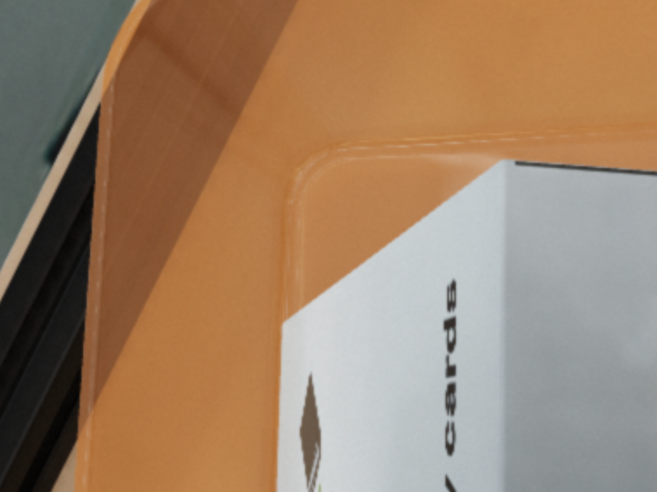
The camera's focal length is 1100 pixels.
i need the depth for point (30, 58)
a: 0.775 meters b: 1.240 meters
b
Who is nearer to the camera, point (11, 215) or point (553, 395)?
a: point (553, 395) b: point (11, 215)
a
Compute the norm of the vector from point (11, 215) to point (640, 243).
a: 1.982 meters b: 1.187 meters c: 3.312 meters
b
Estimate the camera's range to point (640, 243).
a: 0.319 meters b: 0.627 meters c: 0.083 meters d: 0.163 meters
c
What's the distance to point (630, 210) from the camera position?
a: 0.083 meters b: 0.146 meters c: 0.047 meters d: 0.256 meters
a
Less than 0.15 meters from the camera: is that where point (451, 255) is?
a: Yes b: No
a
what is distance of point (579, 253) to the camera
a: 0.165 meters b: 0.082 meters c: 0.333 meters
b
